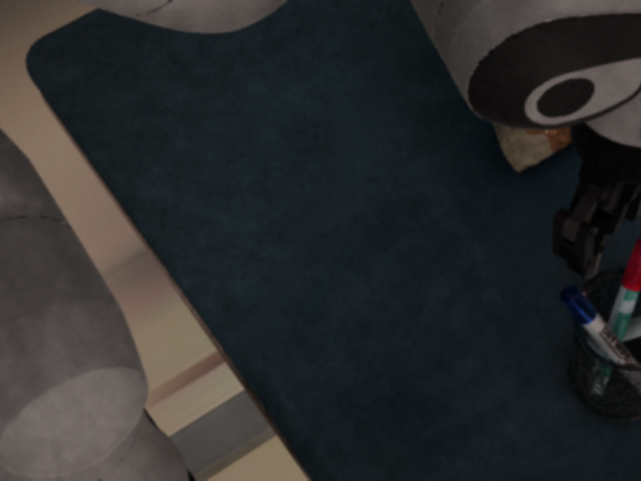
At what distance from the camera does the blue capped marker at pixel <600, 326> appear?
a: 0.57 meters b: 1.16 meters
b
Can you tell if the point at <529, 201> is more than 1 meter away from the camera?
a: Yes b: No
a
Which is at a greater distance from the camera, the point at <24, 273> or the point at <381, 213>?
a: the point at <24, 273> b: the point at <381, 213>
b
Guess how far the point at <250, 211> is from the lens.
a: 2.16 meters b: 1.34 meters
b
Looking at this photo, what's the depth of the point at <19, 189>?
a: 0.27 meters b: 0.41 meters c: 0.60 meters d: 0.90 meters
d
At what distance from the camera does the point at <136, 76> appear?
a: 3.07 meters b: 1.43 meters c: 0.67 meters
b
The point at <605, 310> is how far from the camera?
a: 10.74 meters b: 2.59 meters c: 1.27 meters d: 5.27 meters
c
